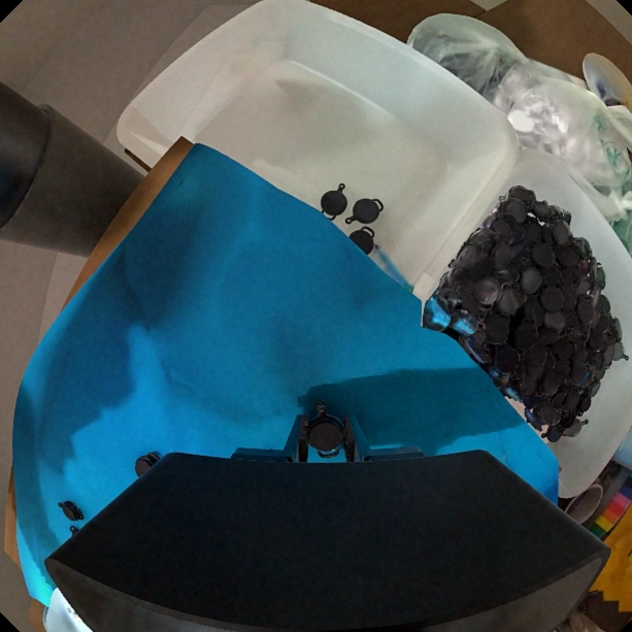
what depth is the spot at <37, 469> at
20.1 centimetres.

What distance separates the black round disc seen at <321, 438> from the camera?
17.5 centimetres.

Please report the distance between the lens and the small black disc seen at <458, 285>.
21.7 centimetres.

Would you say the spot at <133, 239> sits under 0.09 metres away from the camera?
Nope.

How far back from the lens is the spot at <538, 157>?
19.4 centimetres.

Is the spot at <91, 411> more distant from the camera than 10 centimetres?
Yep.

